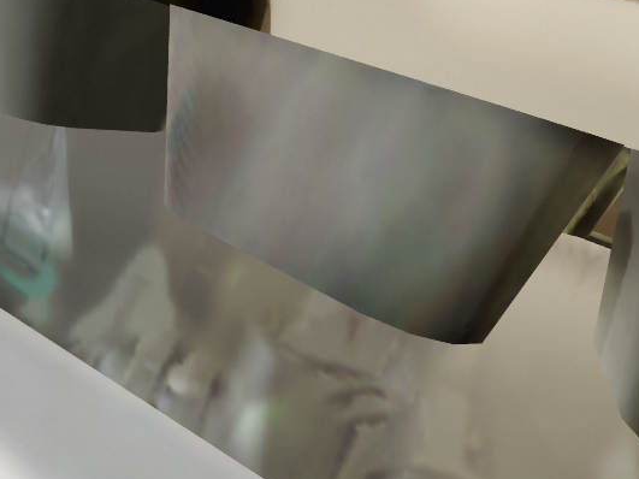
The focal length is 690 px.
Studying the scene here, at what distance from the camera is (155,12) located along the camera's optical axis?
0.602ft

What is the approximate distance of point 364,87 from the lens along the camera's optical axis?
0.103 meters

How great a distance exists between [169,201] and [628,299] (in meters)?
0.086

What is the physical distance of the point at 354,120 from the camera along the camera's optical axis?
10.5 centimetres

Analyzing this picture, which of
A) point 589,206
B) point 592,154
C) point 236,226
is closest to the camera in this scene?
point 592,154

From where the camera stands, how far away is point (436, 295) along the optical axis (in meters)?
0.109

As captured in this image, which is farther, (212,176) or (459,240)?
(212,176)

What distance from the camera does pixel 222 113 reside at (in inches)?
4.74

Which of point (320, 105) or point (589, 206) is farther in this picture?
point (589, 206)

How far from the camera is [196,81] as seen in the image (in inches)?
4.82

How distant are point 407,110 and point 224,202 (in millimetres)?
41

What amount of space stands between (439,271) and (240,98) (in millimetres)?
45

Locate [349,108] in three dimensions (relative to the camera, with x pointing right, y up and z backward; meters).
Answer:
(0.005, 0.020, -0.105)

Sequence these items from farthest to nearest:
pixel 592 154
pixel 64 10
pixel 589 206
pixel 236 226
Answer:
pixel 589 206 > pixel 64 10 > pixel 236 226 > pixel 592 154

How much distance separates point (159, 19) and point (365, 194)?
0.108 m

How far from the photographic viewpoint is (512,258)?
10.7cm

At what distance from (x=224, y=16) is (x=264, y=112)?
0.270m

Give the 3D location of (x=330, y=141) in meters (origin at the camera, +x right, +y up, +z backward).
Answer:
(0.002, 0.016, -0.109)

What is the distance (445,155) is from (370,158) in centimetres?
1.2

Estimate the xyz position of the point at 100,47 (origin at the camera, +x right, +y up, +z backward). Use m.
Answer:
(-0.057, 0.050, -0.174)

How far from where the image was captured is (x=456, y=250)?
105 millimetres

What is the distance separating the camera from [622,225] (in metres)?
0.130

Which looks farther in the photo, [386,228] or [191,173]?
[191,173]
